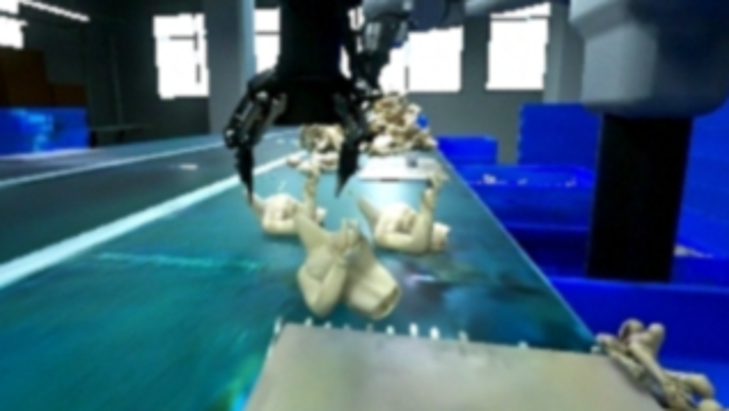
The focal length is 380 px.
Q: I'd like to know the distance between pixel [620, 366] and the cream figure torso @ [271, 216]. Answer in a sentence.
A: Measured in 3D, the distance from pixel [620, 366] to the cream figure torso @ [271, 216] is 280 mm.
Q: ok so pixel [361, 265] and the cream figure torso @ [271, 216], which one is further away from the camera in this shot
Answer in a sentence.
A: Between the cream figure torso @ [271, 216] and pixel [361, 265], the one that lies farther from the camera is the cream figure torso @ [271, 216].
Q: Give me the range from the camera to pixel [633, 223]. Answer in a sentence.
A: Pixel [633, 223] is at a depth of 736 mm.
Q: If you measured straight from pixel [633, 223] to pixel [562, 196] with a ruler, what would you get? Answer in a sentence.
A: The real-world distance between pixel [633, 223] and pixel [562, 196] is approximately 382 mm.
